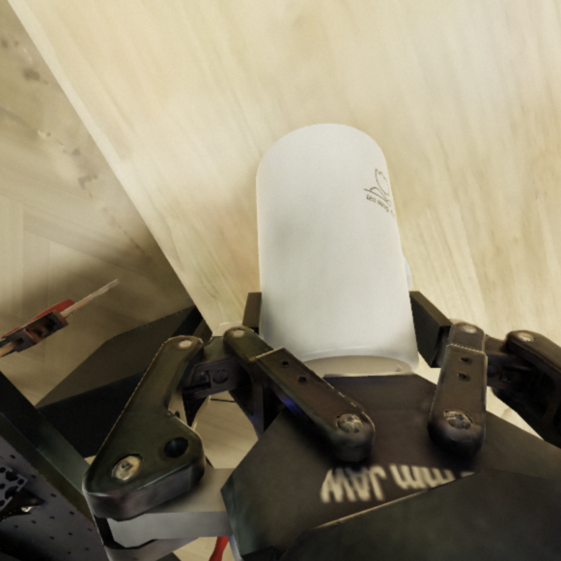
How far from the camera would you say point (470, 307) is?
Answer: 26.7 centimeters
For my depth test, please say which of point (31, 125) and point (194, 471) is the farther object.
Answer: Point (31, 125)
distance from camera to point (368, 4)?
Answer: 20.1 centimeters
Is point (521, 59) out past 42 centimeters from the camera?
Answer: No
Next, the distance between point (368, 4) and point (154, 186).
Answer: 19.7 centimeters
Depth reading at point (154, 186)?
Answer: 26.5 centimeters
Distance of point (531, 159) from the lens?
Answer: 22.0 centimeters
